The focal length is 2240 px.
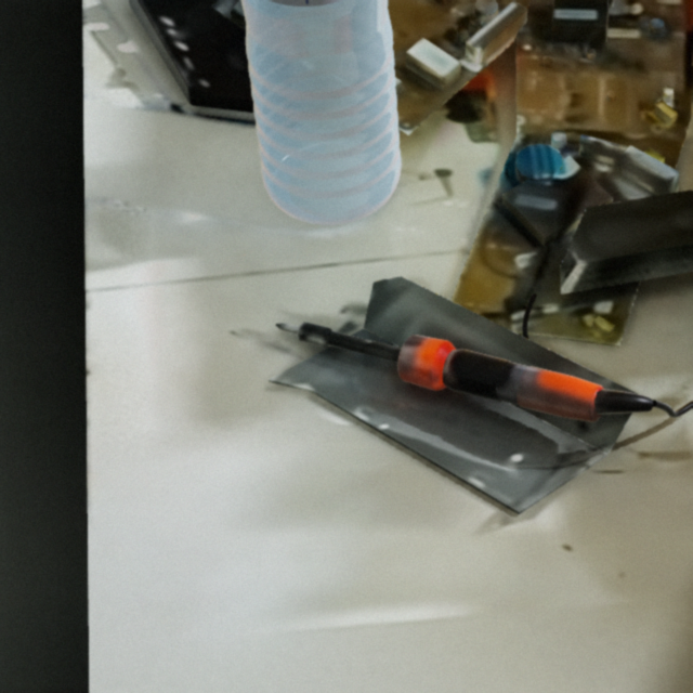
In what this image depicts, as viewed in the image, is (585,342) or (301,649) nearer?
(301,649)

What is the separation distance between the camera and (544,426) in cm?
127.9

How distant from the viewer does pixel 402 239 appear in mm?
1392

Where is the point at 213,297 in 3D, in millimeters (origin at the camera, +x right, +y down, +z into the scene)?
(-81, -30, 1369)

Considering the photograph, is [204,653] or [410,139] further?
[410,139]

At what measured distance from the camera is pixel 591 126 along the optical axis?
1.419 m

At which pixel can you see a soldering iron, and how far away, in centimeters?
(468,370), 127.1 centimeters

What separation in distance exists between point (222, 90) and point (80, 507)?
0.302 m

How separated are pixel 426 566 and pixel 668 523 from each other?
5.35 inches

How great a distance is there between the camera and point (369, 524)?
1.243 meters

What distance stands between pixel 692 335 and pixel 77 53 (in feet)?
2.378

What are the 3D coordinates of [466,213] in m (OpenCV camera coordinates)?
(0.075, -0.083, 1.404)

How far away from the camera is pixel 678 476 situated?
125.1 centimetres

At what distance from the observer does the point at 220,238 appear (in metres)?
1.403

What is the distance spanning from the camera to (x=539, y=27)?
1474mm

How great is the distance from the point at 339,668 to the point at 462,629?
2.73 inches

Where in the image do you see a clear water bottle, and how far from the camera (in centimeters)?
(347, 153), 135.1 centimeters

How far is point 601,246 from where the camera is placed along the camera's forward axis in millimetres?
1316

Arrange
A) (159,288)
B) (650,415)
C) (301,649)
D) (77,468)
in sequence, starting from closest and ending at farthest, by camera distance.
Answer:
(301,649) → (650,415) → (159,288) → (77,468)
